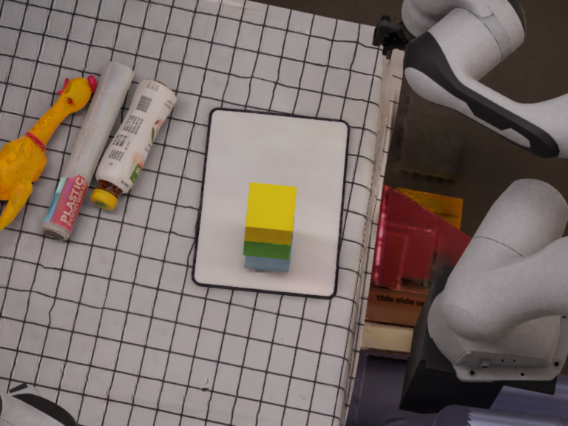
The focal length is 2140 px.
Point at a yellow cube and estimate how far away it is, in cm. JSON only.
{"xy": [268, 214], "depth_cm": 317.2}
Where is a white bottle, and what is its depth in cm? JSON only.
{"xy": [117, 179], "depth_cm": 334.0}
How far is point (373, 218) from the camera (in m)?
3.46
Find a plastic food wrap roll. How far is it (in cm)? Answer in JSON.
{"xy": [89, 138], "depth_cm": 337.3}
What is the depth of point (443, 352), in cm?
332.2
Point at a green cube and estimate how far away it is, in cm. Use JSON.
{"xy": [282, 253], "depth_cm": 326.7}
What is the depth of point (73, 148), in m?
3.38
